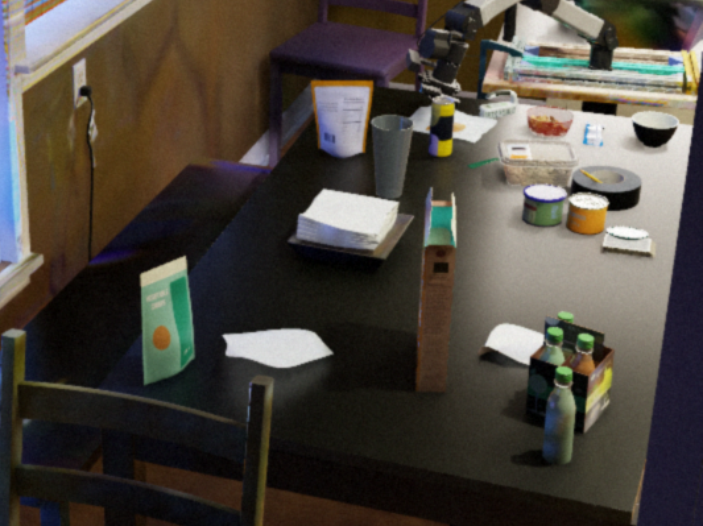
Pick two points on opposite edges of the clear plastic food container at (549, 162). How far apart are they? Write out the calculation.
Physical span ≈ 18.2 cm
Edge pixels: (500, 161), (580, 163)
Span in pixels = √((580 - 500)² + (163 - 161)²) = 80 px
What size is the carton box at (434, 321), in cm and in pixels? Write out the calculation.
Physical span ≈ 34.1 cm
Edge pixels: (430, 391), (442, 201)
Span in pixels = √((442 - 430)² + (391 - 201)²) = 190 px
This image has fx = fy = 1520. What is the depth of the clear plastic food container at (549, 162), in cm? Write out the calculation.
Depth = focal length × physical span / span in pixels = 1520 × 18.2 / 80 = 345.8 cm
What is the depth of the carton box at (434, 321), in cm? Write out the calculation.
Depth = focal length × physical span / span in pixels = 1520 × 34.1 / 190 = 272.8 cm
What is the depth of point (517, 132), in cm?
382.7
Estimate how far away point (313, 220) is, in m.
3.112
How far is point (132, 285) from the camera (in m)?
3.651
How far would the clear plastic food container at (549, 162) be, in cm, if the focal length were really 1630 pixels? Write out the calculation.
Depth = focal length × physical span / span in pixels = 1630 × 18.2 / 80 = 370.8 cm
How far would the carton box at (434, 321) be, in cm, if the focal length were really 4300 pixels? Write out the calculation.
Depth = focal length × physical span / span in pixels = 4300 × 34.1 / 190 = 771.7 cm
